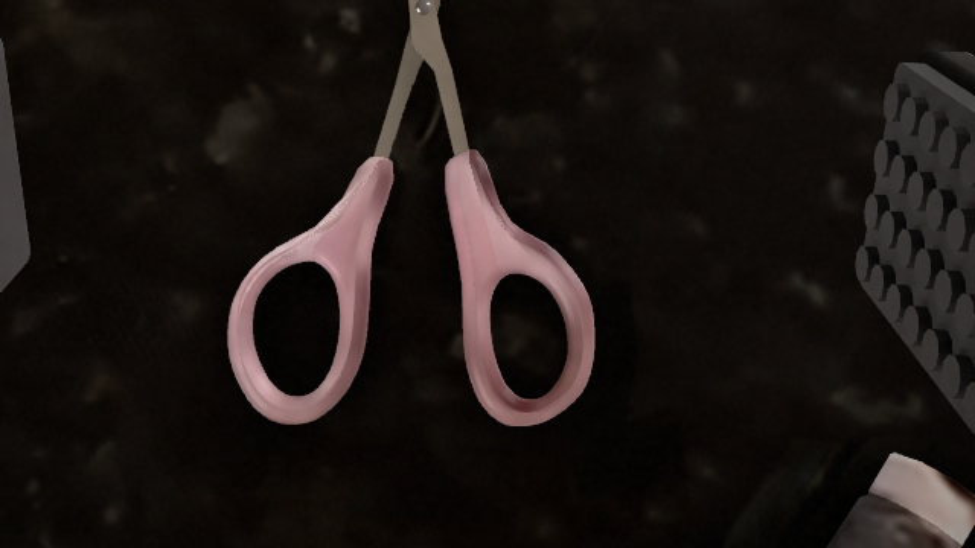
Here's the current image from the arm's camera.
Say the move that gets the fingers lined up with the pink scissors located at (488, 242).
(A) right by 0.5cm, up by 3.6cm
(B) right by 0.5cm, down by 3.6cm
(B)
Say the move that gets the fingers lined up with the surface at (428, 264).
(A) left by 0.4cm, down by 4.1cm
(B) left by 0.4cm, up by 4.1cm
(A)
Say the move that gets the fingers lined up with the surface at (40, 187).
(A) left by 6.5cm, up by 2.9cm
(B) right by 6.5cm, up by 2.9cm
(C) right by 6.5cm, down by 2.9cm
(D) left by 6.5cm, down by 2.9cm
(D)
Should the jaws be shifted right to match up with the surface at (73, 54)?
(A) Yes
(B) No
(B)
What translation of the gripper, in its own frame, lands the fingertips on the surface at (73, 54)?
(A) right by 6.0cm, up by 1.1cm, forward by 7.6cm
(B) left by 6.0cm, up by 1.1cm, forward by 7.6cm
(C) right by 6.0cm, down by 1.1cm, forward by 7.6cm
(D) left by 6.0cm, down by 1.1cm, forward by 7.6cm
(D)
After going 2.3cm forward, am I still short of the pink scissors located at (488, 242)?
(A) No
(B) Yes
(B)
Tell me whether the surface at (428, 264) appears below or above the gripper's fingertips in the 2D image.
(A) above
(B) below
(B)
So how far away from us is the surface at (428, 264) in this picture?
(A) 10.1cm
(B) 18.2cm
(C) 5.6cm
(B)
